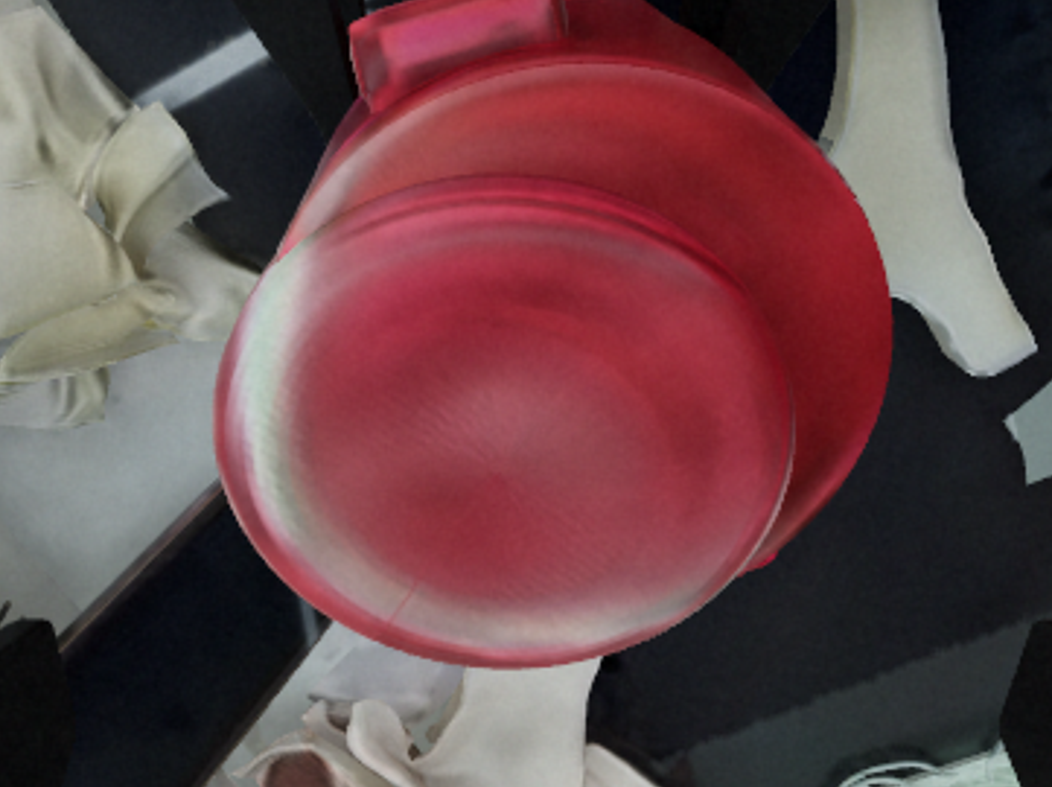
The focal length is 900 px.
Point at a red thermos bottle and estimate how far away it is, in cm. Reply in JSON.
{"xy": [578, 220], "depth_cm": 7.9}
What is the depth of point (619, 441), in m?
0.090
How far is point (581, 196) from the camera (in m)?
0.080
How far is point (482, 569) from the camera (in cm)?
9.9
